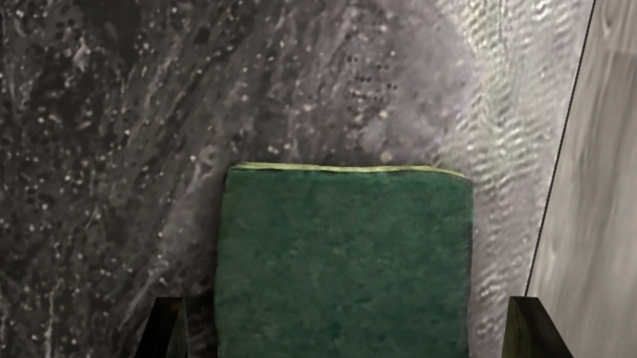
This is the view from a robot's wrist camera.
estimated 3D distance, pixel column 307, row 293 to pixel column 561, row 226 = 38.7 in
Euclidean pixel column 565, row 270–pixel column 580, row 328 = 3.7 in
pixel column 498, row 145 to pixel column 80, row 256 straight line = 5.1 in
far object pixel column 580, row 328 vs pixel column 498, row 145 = pixel column 580, row 328
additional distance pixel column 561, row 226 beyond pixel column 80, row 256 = 34.6 in
